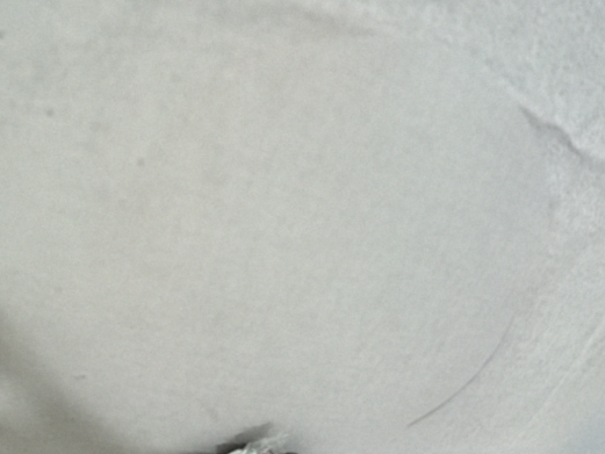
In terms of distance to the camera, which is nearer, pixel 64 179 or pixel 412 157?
pixel 64 179

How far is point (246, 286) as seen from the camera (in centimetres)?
13.4

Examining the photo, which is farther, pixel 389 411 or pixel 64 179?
pixel 389 411

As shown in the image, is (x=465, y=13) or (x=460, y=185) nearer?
(x=465, y=13)

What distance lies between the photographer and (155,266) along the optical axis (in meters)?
0.12

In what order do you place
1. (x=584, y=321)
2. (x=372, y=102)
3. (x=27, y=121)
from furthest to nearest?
(x=584, y=321) > (x=372, y=102) > (x=27, y=121)

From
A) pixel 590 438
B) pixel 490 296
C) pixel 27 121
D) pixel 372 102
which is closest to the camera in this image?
pixel 27 121

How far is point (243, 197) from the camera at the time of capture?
122mm

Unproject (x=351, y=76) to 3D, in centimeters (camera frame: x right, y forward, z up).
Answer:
(1.4, 11.6, 4.0)

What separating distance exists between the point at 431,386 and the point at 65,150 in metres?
0.16

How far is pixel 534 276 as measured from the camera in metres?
0.17

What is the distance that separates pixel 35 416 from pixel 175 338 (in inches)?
2.64

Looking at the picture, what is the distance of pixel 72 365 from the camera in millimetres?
131

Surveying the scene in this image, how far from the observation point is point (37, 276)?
0.12 metres

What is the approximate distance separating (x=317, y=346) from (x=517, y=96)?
0.10 metres

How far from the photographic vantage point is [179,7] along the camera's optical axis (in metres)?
0.10

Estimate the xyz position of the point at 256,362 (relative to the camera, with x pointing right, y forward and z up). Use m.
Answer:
(-0.015, 0.147, -0.046)

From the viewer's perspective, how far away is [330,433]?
6.80 inches

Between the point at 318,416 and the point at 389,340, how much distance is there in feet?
0.14

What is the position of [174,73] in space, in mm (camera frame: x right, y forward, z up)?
(-31, 105, 38)

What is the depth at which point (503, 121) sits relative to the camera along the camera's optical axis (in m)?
0.13

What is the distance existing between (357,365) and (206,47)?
118 millimetres

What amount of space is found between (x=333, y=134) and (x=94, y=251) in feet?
0.24
